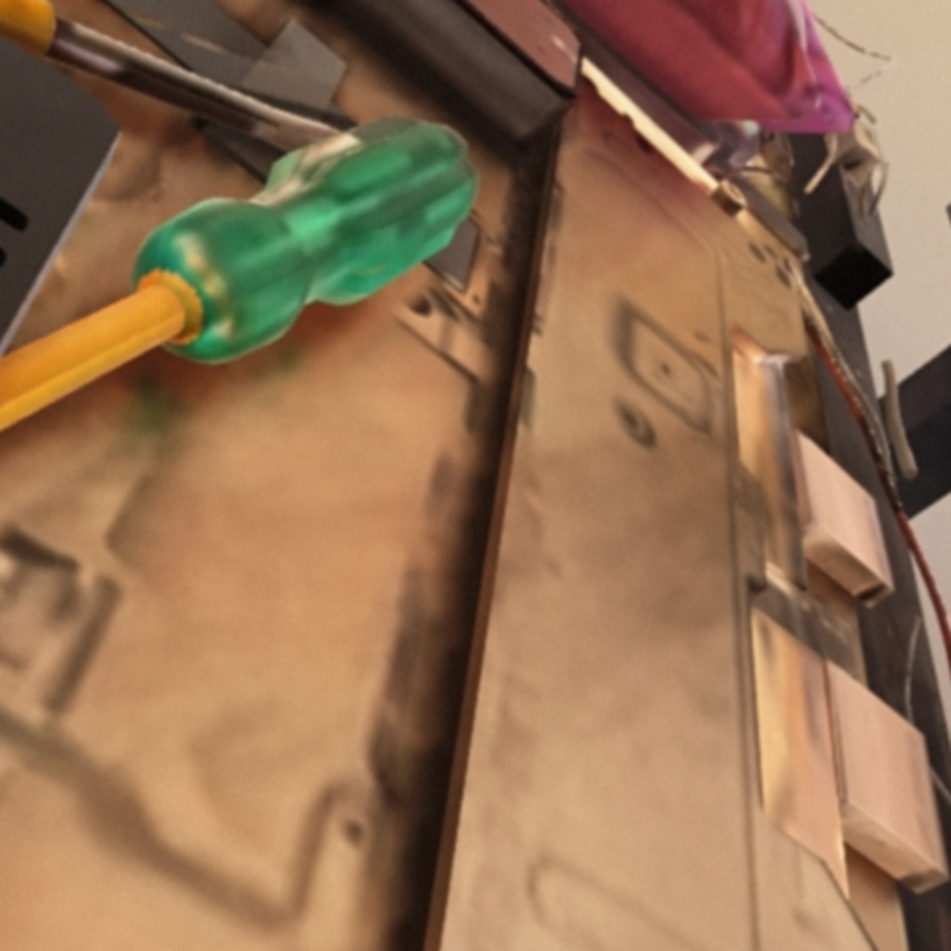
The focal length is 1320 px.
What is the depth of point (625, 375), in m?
0.281
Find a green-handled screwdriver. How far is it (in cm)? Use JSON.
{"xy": [415, 175], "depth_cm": 22.6}
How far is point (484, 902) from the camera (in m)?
0.165
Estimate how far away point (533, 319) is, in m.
0.266
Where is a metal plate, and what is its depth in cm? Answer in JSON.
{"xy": [573, 797], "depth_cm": 18.9}
